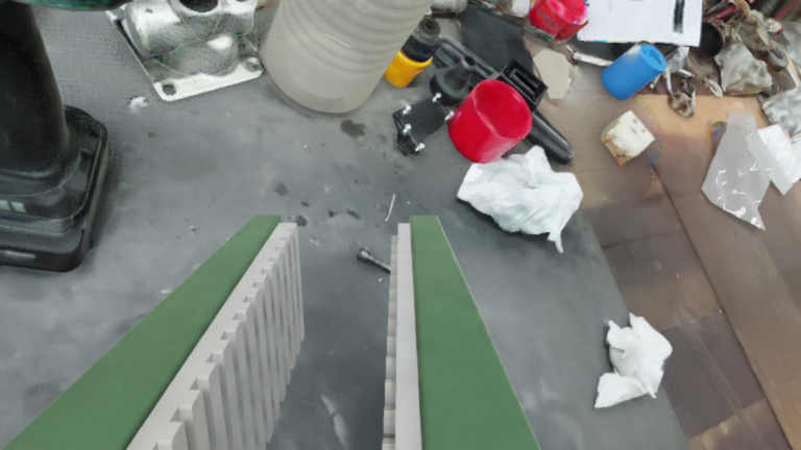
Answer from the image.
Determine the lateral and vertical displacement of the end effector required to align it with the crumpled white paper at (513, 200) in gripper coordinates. Shift 87 millimetres right and 62 millimetres down.
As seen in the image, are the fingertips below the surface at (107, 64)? Yes.
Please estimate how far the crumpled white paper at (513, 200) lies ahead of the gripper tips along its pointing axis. 271 millimetres forward.
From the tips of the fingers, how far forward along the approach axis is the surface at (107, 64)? About 242 millimetres along the axis.
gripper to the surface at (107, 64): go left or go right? Left, I think.
